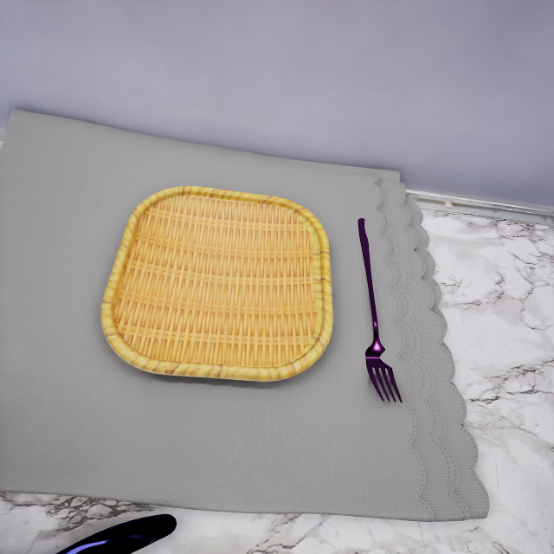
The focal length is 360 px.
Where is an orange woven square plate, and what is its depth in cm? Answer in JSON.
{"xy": [204, 291], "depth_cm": 34.5}
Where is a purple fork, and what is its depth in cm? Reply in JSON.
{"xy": [372, 360], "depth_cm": 33.6}
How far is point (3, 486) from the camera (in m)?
0.24
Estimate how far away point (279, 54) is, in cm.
35.4
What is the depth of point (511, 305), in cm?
40.0
